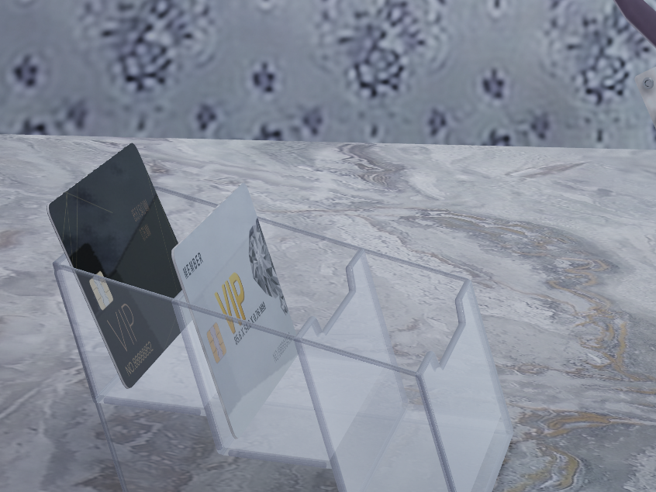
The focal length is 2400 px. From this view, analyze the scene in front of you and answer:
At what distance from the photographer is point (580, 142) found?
1208 mm

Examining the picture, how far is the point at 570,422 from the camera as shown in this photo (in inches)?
28.81

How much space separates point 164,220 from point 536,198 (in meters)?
0.330

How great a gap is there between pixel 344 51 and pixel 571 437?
488 mm

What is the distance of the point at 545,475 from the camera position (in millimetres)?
685

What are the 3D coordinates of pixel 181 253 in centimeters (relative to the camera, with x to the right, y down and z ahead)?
(-3.9, 0.2, 63.2)

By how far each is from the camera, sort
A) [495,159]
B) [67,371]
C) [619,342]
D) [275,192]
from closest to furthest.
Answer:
[67,371]
[619,342]
[275,192]
[495,159]

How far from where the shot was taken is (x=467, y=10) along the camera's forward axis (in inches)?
46.54

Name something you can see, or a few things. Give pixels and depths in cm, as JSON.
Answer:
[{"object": "clear plastic card rack", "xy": [228, 409], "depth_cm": 62.7}]

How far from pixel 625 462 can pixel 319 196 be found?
0.316 m

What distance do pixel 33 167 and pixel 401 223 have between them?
163mm

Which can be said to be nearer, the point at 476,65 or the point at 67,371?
the point at 67,371

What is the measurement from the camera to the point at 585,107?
3.951 ft

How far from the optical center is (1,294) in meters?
0.825

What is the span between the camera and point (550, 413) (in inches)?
29.10

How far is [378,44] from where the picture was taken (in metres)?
1.179

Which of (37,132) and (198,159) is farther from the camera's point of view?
(37,132)

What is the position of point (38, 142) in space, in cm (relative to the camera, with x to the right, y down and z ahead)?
(-12.7, -4.5, 105.3)
